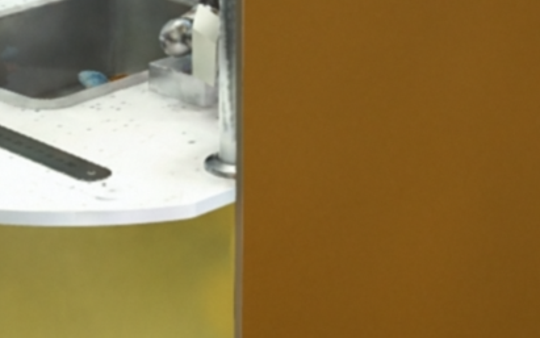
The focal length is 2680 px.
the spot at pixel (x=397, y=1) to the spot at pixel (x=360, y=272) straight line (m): 0.17
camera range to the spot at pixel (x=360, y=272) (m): 1.69
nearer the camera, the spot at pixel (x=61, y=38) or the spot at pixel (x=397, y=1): spot at pixel (x=397, y=1)
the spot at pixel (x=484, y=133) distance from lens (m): 1.75
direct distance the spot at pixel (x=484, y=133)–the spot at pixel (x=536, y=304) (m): 0.16
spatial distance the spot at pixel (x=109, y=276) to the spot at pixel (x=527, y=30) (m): 0.32
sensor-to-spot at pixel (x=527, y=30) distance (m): 1.76
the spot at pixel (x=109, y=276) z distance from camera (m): 1.68
